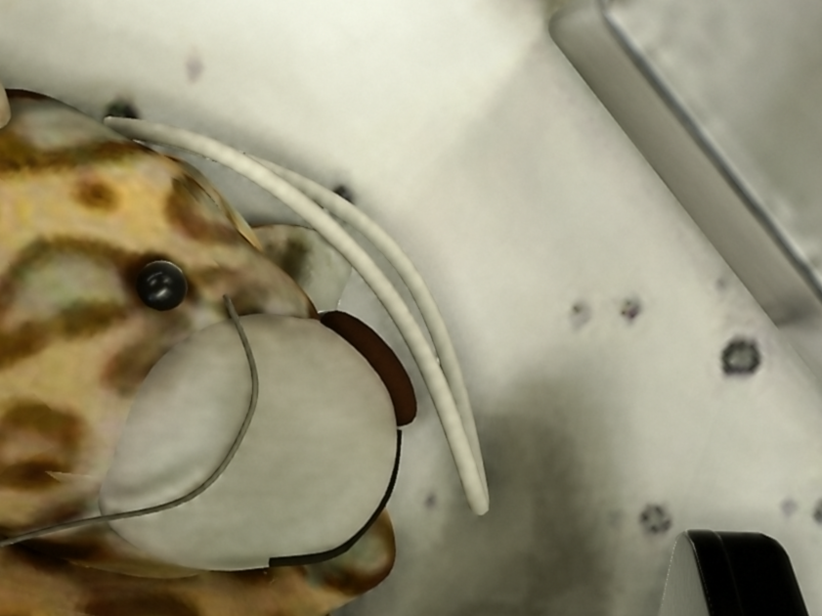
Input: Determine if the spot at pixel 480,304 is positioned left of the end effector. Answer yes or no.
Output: No.
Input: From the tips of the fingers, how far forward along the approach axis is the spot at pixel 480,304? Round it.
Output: For the fingertips to be even with the spot at pixel 480,304, the arm must advance 2 centimetres.
